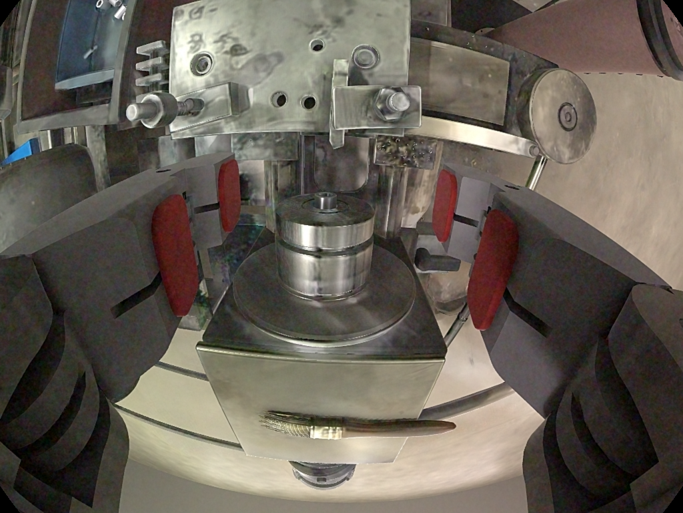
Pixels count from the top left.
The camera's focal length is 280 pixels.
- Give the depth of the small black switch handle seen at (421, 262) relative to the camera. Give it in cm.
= 49
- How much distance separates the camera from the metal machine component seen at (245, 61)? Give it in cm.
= 16
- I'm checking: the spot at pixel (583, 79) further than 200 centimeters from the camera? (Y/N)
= N
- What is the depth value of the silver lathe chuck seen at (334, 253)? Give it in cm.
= 18
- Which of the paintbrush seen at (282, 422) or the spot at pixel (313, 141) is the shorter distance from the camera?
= paintbrush seen at (282, 422)
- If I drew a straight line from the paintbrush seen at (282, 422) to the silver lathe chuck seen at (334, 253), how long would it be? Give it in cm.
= 13
